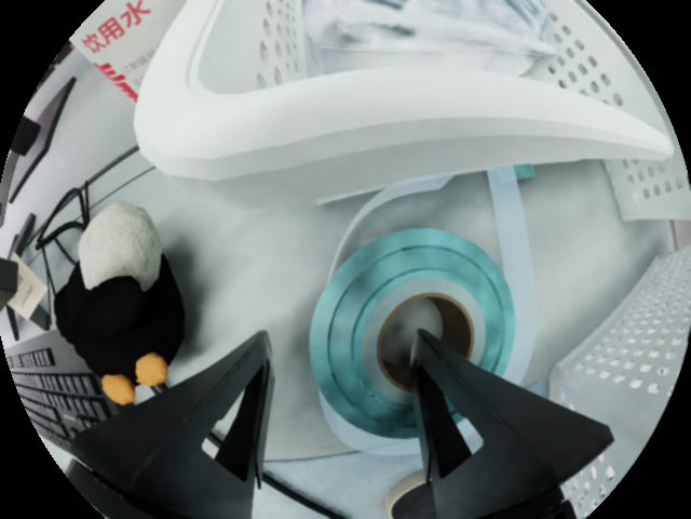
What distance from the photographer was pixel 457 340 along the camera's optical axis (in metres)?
0.101

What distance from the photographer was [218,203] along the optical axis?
3.4cm

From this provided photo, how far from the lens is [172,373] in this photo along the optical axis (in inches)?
4.42

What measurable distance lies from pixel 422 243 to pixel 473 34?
13.6cm

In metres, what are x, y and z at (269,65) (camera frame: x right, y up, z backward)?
(-0.026, 0.066, -0.062)

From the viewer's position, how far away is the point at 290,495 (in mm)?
99

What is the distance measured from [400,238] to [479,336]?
54 mm

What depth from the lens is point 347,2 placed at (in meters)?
0.070

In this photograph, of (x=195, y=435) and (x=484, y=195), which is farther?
(x=484, y=195)

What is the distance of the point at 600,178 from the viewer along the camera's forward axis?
0.134m

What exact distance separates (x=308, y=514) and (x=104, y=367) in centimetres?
16.0

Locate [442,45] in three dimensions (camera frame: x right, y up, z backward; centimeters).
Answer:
(4.6, 10.2, -7.8)

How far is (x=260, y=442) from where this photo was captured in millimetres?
66

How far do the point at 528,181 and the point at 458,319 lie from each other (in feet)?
0.376

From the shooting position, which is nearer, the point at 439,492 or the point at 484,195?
the point at 439,492

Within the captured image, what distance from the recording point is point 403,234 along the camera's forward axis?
0.309ft

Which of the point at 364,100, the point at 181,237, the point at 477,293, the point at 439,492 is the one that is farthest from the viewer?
the point at 181,237
